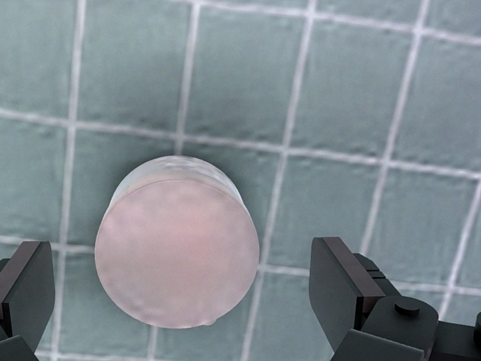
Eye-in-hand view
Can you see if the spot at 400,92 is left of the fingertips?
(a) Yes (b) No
(b) No
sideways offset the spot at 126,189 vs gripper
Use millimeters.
left by 17 mm
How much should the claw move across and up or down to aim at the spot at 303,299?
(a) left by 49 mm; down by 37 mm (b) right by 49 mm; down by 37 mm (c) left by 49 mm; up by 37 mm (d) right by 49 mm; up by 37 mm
(b) right by 49 mm; down by 37 mm
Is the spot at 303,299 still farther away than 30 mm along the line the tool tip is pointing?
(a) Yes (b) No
(a) Yes
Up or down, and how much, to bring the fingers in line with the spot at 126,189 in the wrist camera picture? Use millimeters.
up by 19 mm
